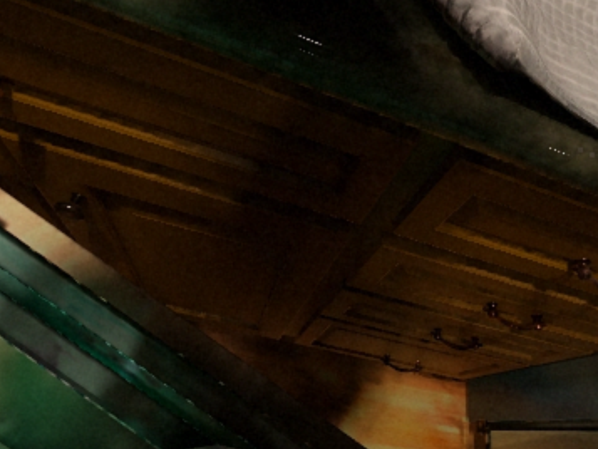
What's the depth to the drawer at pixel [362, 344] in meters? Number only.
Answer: 0.813
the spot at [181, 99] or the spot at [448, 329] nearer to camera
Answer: spot at [181, 99]
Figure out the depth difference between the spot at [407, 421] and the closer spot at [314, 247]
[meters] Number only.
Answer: 0.536
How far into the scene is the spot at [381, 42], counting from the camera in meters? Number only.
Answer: 0.229
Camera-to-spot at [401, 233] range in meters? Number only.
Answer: 0.382
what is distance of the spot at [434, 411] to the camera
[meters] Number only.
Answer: 1.010
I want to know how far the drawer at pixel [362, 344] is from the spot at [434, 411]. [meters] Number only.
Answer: 0.415
